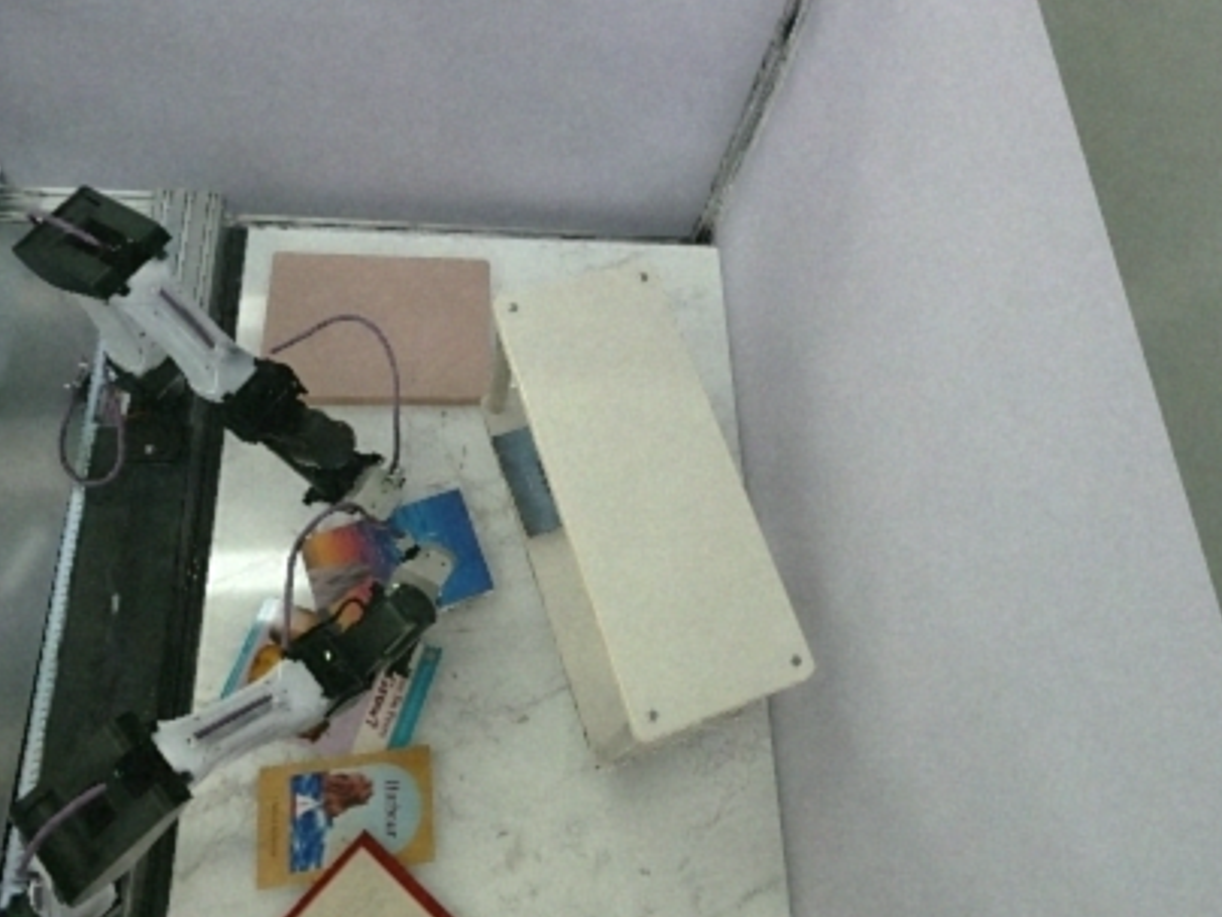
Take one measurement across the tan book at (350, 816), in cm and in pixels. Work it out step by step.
True size ~ 19.2 cm
Edge pixels: (257, 829), (431, 805)
Size in pixels = sqrt((431 - 257)**2 + (829 - 805)**2) = 176 px
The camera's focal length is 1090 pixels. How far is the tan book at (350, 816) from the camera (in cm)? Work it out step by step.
Depth = focal length * true size / size in pixels = 1090 * 19.2 / 176 = 118.9 cm
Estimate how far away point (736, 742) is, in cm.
139.9
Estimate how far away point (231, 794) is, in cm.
125.1
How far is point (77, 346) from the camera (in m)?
1.444
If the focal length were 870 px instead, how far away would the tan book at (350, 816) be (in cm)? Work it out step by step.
Depth = focal length * true size / size in pixels = 870 * 19.2 / 176 = 94.9 cm
